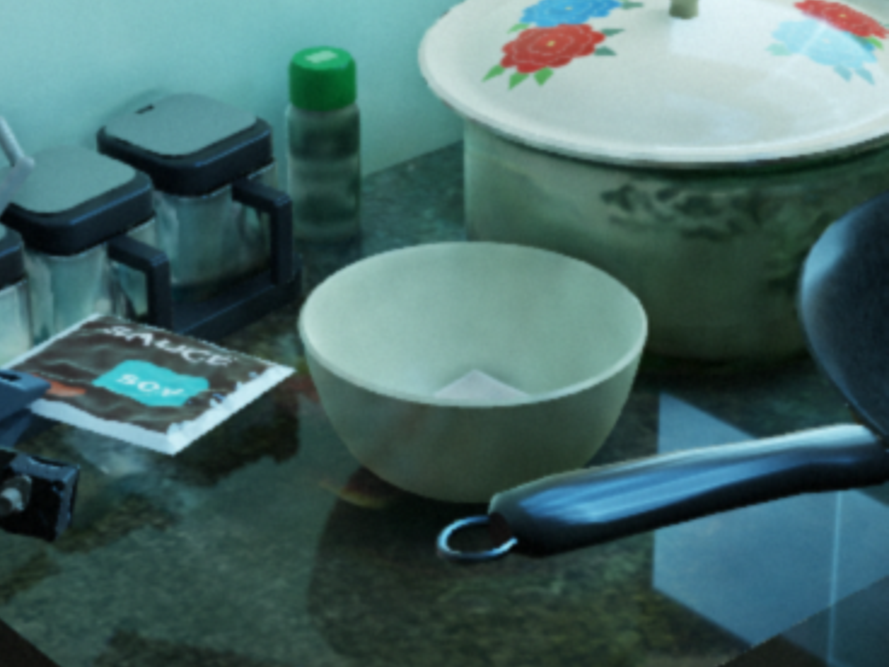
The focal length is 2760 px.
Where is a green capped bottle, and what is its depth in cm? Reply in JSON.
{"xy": [310, 148], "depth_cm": 151.7}
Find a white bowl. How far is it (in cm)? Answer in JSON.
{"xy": [537, 322], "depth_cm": 134.9}
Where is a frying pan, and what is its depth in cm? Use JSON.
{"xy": [846, 354], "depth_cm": 109.2}
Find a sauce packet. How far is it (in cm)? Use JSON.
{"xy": [124, 390], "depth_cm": 119.7}
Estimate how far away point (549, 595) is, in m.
1.21
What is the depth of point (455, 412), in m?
1.22
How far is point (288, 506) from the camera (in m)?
1.29
